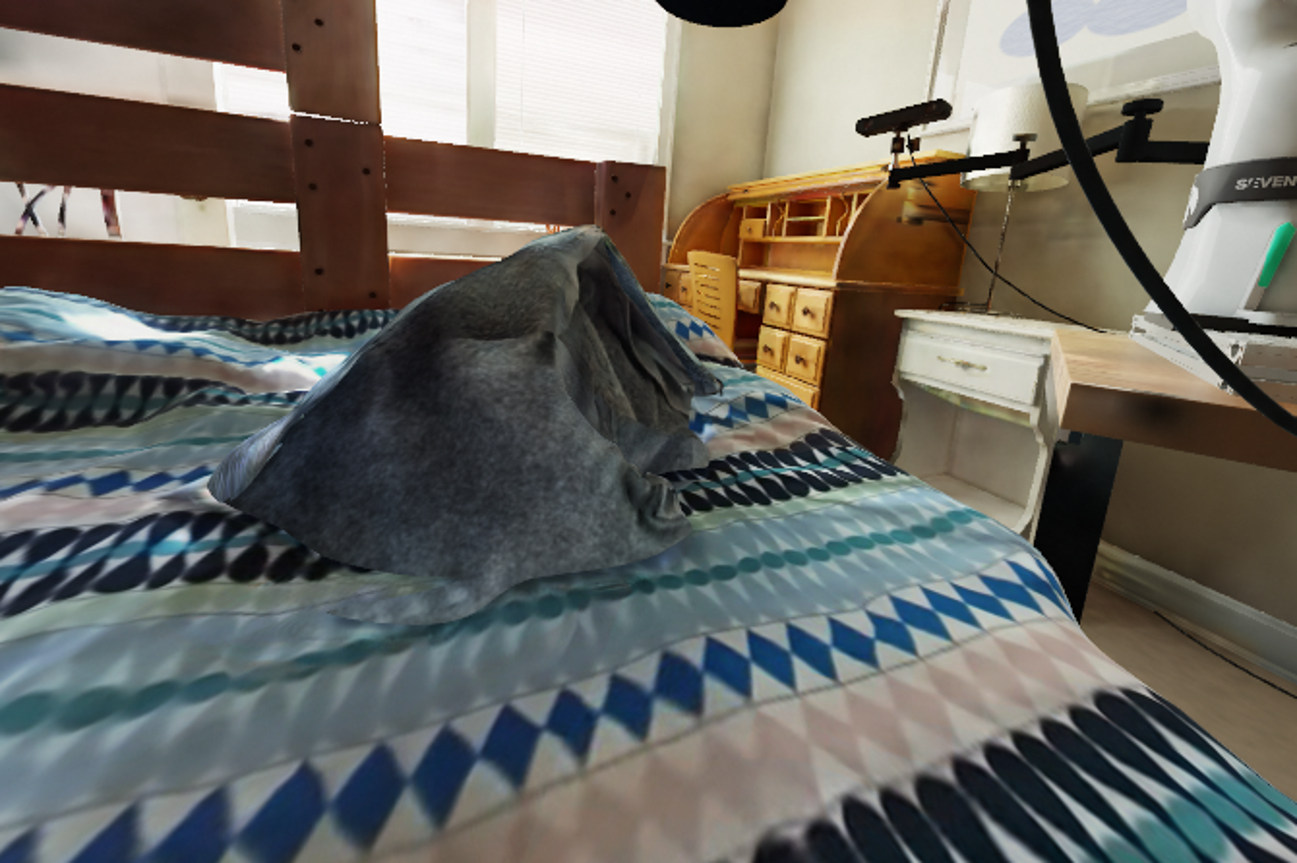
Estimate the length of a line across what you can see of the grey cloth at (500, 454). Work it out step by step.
Physical size ≈ 31.5 cm
Edges: (357, 566), (669, 325)
Apparent size = √((669 − 357)² + (566 − 325)²) = 394 px
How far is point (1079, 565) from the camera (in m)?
0.574
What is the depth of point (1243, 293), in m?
0.458
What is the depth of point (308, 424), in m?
0.361
